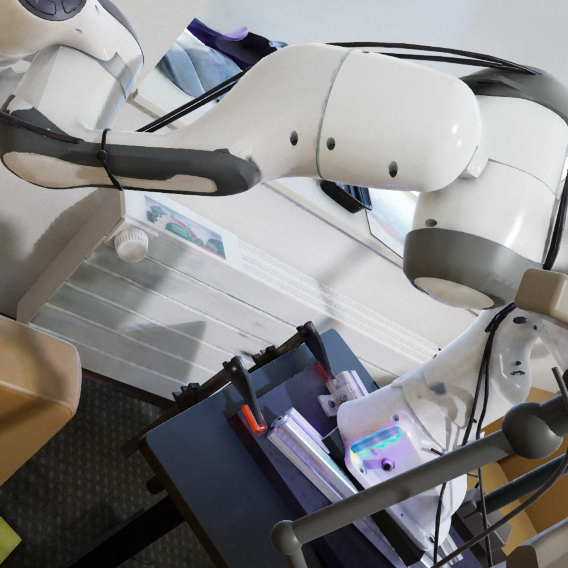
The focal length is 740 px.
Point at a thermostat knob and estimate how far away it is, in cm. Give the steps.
Pixel: (136, 239)
Edges: (131, 227), (131, 262)
Span in the image = 262 - 227 = 35 px
Actual span: about 6.8 cm
Distance from the camera = focal length * actual span / span in the image = 740 * 6.8 / 35 = 143.8 cm
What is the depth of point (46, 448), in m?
1.74
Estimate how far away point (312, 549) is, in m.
0.95
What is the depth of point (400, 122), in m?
0.56
